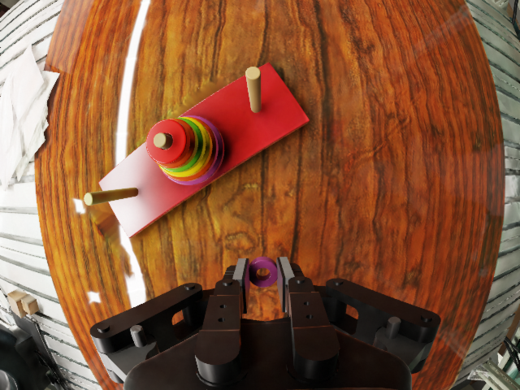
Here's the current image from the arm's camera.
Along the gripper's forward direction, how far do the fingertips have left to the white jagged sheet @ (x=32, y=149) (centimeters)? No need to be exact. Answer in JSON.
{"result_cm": 3}
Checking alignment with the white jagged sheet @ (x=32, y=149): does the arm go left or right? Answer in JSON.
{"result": "left"}
